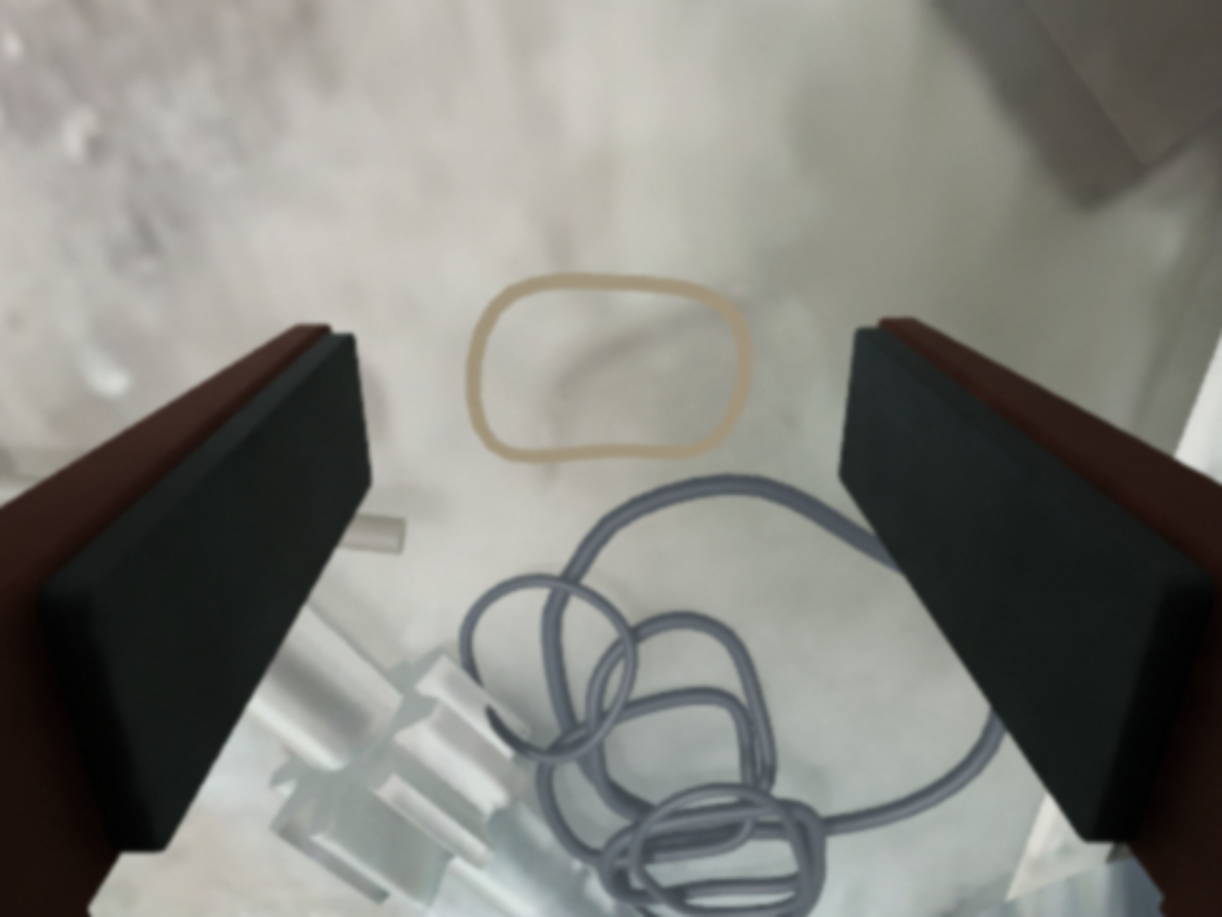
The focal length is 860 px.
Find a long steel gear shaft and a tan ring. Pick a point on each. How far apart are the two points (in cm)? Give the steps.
Long steel gear shaft: at (352, 797), depth ≈ 13.8 cm
Tan ring: at (730, 314), depth ≈ 12.8 cm
Offset in the image plane ≈ 9.6 cm
Depth offset = 13.8 - 12.8 = 1.0 cm
Total distance = √(offset in the image plane² + depth offset²) = √(9.6² + 1.0²) = 9.7 cm
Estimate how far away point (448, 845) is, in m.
0.139
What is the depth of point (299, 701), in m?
0.136
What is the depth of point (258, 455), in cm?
7.1
